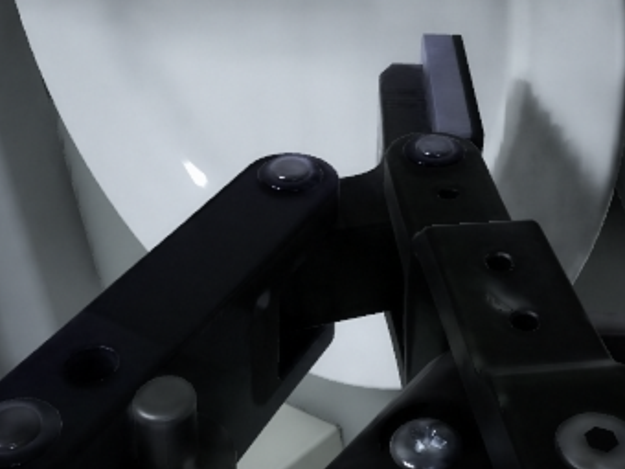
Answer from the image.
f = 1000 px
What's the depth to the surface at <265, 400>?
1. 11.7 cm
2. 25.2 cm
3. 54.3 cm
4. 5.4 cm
1.
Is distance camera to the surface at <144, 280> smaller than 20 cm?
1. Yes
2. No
1.
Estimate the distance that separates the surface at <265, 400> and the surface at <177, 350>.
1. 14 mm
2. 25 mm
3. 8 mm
2.
